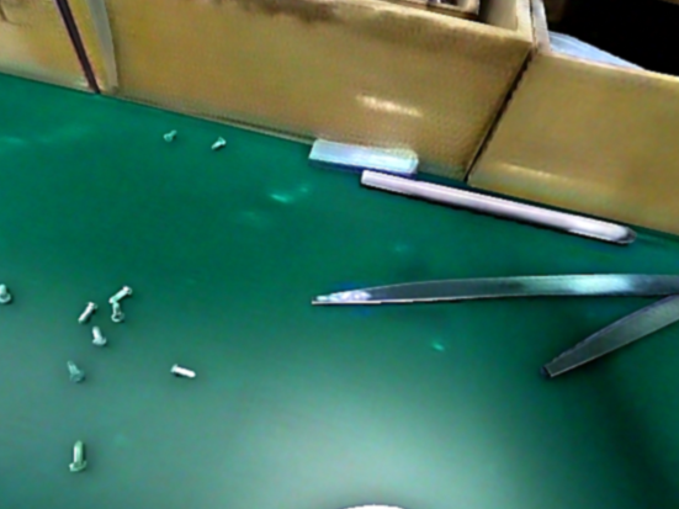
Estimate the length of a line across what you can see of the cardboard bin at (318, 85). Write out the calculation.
Real size ≈ 20.3 cm
Edge pixels: (90, 64), (522, 64)
Size in the image = 522 - 90 = 432 px
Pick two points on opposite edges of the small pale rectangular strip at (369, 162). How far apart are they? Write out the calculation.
Real size ≈ 5.2 cm
Edge pixels: (310, 152), (417, 170)
Size in the image = sqrt((417 - 310)^2 + (170 - 152)^2) = 109 px
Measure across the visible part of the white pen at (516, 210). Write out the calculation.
Real size ≈ 12.2 cm
Edge pixels: (362, 176), (635, 237)
Size in the image = sqrt((635 - 362)^2 + (237 - 176)^2) = 280 px
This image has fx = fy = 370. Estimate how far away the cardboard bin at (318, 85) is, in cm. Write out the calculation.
Depth = focal length * real size / size in the image = 370 * 20.3 / 432 = 17.4 cm
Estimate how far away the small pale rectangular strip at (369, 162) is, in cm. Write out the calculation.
Depth = focal length * real size / size in the image = 370 * 5.2 / 109 = 17.7 cm
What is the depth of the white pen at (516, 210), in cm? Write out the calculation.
Depth = focal length * real size / size in the image = 370 * 12.2 / 280 = 16.1 cm
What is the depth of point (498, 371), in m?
0.126
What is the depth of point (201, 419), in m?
0.109
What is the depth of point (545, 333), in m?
0.136
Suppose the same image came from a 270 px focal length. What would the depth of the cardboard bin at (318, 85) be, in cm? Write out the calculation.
Depth = focal length * real size / size in the image = 270 * 20.3 / 432 = 12.7 cm
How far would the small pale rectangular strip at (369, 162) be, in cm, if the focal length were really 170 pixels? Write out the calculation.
Depth = focal length * real size / size in the image = 170 * 5.2 / 109 = 8.1 cm
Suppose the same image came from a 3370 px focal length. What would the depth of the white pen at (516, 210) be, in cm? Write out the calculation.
Depth = focal length * real size / size in the image = 3370 * 12.2 / 280 = 146.8 cm
